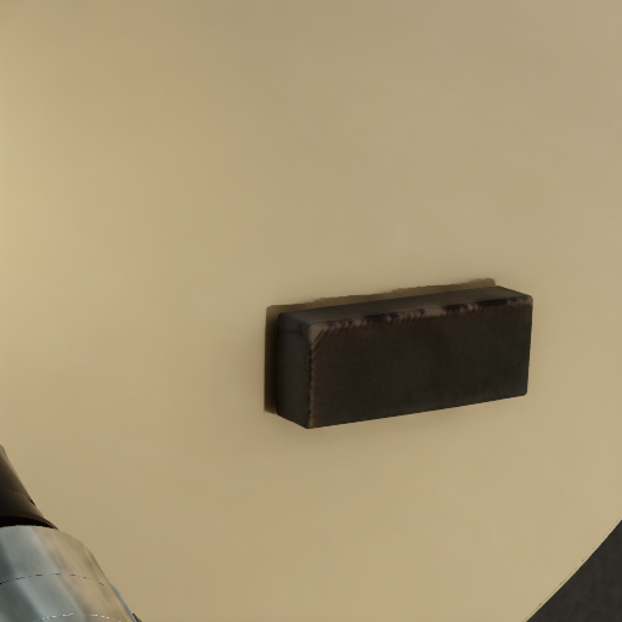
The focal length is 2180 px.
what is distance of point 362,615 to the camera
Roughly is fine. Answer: around 41 inches
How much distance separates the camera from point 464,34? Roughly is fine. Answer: around 40 inches
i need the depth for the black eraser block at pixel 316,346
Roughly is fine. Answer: around 38 inches
